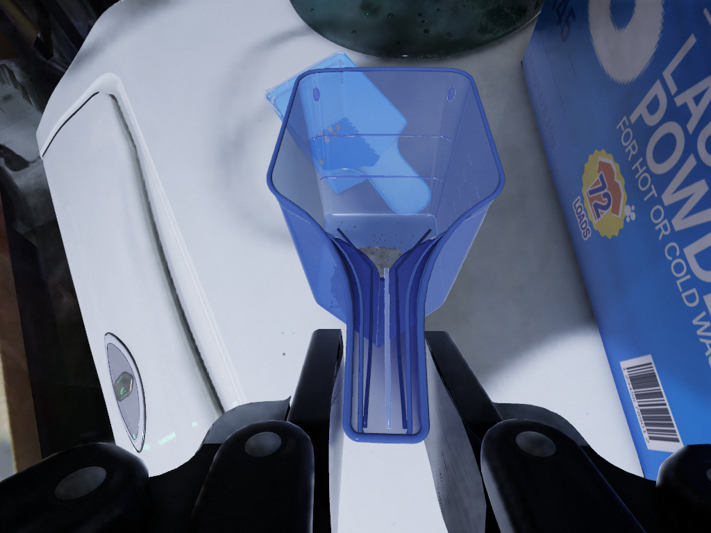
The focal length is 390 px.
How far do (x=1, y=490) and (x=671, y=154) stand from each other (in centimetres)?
20.8

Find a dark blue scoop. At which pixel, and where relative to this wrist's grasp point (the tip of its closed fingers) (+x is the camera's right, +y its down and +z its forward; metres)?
[382,146], offset (0.005, -0.074, 0.071)

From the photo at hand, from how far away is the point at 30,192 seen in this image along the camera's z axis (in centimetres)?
148.5

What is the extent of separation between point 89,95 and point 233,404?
0.329 metres

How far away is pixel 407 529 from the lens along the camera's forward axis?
197mm

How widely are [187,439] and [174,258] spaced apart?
0.127 meters

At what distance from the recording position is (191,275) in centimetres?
27.5

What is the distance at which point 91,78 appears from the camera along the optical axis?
367mm

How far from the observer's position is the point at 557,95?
24.3 centimetres

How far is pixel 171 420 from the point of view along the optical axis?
0.264 m

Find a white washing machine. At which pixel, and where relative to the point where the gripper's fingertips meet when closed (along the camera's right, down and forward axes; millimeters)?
(156,429), offset (-145, 91, 180)

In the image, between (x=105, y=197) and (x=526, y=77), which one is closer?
(x=526, y=77)

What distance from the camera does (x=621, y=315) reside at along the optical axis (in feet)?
0.654

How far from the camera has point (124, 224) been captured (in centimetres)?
30.4

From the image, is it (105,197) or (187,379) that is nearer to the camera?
(187,379)

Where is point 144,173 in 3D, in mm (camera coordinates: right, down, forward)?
(-173, -77, 320)

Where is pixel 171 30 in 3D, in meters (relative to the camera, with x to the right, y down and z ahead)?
(-0.163, -0.209, 0.346)

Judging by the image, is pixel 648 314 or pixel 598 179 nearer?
pixel 648 314
